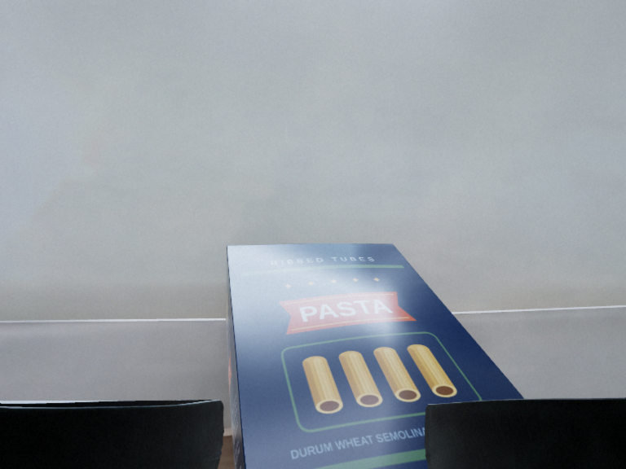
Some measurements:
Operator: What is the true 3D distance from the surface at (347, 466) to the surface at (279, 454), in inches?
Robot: 1 inch
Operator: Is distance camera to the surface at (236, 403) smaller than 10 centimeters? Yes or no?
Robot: no
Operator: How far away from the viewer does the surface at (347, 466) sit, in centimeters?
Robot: 14 centimeters
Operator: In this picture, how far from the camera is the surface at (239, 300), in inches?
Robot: 9 inches
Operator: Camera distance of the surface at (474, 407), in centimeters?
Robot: 5 centimeters
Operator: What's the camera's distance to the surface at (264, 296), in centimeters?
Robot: 23 centimeters
